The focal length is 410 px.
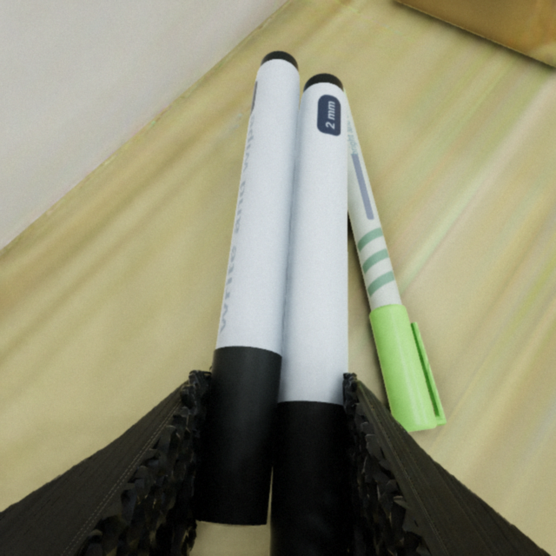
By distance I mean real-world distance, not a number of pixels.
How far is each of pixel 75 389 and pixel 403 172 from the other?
0.149 metres

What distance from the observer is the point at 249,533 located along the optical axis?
0.120m

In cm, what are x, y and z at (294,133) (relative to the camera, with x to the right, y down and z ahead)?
(0.5, -4.7, 13.0)

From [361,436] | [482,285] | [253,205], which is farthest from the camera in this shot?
[482,285]

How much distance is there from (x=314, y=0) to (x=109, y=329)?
0.192 metres

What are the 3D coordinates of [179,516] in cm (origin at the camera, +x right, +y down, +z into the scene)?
(-1.9, 4.6, 7.8)

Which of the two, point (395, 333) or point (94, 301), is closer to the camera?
point (395, 333)

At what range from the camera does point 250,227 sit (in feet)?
0.359

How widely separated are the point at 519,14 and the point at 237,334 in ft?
0.618

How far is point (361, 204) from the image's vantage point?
5.85 inches

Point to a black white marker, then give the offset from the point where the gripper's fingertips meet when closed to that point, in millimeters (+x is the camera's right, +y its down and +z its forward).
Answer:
[279, 114], offset (1, -81, 28)

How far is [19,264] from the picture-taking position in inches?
6.23

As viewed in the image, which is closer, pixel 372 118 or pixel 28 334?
pixel 28 334

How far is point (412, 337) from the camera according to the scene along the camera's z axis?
0.425 ft

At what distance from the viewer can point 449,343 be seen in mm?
139

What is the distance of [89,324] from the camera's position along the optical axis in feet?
0.484

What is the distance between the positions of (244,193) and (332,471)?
0.247 ft

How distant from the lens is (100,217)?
16.5cm
